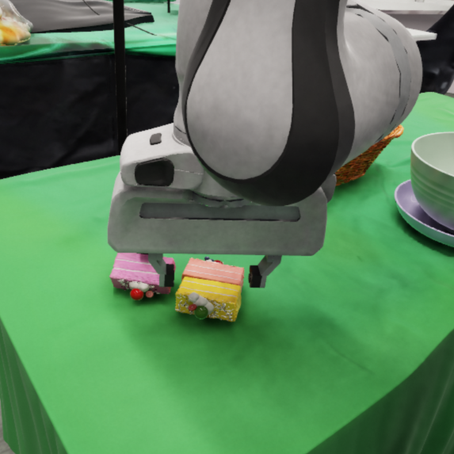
Q1. What is the longest dimension of the yellow cake at pixel (228,301)? Report lengths in millimeters.
A1. Around 69 mm, longest side.

Q2. What's the depth of the salmon pink cake at pixel (201,267) in this frame? Report lengths in millimeters.
A2. The camera is 544 mm from the salmon pink cake at pixel (201,267).

Q3. How far does the camera sit from the yellow cake at pixel (228,301)? Report lengths in millimeters.
A3. Around 495 mm.

Q4. If you measured straight from the yellow cake at pixel (228,301) to the salmon pink cake at pixel (201,267) with a ruler, what would you get? Report lengths in millimeters.
A4. About 64 mm apart.

